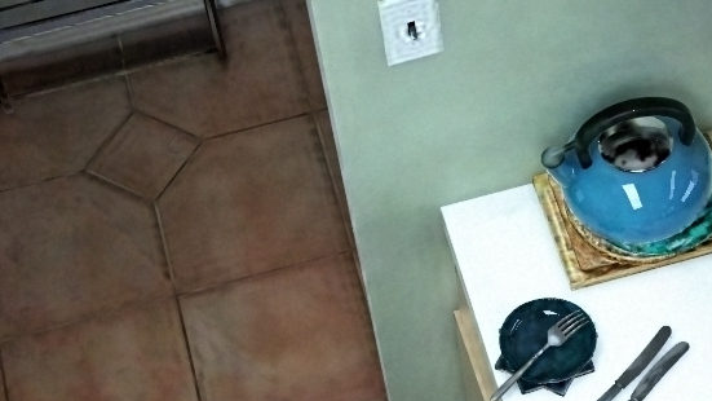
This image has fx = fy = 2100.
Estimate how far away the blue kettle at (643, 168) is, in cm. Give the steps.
True size ≈ 20.3 cm
Edge pixels: (571, 212), (702, 134)
Size in pixels = √((702 − 571)² + (212 − 134)²) = 152 px
Distance from the camera = focal length × true size / size in pixels = 2100 × 20.3 / 152 = 280.5 cm
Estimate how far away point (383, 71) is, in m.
2.673
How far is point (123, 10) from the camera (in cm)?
433.1
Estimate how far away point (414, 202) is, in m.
2.918
